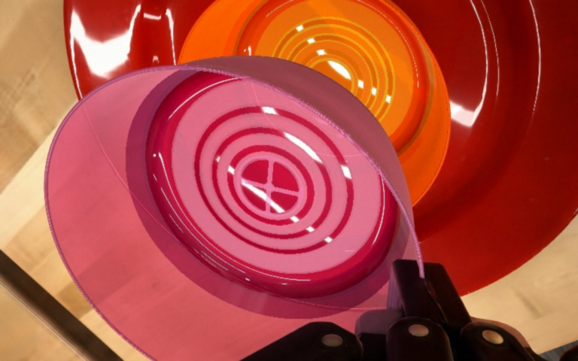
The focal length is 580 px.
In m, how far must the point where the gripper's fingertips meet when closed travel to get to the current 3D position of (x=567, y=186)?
0.13

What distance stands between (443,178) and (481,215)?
2.6 cm

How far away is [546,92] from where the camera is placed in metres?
0.24

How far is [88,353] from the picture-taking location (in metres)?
0.48

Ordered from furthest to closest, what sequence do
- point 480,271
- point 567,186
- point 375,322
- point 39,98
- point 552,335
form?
point 39,98, point 552,335, point 480,271, point 567,186, point 375,322

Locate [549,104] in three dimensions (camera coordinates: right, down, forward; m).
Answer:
(0.109, -0.032, 0.242)

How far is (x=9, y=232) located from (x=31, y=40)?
16.1 centimetres

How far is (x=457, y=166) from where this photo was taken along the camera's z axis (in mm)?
284

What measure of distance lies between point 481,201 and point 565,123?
0.177 feet

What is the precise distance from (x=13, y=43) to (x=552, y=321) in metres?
0.34

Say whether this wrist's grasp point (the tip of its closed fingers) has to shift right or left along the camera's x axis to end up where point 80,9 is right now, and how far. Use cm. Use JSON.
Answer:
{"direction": "left", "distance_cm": 13.6}

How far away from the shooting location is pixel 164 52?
30.0 cm

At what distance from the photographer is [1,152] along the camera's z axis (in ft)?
1.25

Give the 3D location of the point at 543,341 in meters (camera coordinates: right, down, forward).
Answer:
(0.144, 0.091, 0.326)

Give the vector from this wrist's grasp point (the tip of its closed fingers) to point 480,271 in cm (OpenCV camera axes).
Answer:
(6.0, 1.4, 12.2)

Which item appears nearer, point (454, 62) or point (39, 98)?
point (454, 62)

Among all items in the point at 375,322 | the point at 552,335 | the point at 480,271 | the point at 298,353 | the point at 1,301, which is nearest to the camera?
the point at 298,353

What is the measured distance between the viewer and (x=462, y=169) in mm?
283

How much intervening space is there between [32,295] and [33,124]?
17.3 centimetres

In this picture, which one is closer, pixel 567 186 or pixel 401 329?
pixel 401 329

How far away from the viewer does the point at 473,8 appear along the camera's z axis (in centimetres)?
24.6

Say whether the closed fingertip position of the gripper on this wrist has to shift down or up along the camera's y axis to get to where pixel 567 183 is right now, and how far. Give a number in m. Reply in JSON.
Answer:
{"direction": "up", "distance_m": 0.030}

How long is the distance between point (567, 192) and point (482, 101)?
0.05 metres

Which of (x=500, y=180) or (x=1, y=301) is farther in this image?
(x=1, y=301)

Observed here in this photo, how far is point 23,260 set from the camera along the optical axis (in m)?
0.43

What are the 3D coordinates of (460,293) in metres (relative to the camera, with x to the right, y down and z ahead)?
(0.087, 0.058, 0.294)

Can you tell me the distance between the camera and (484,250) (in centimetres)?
28.2
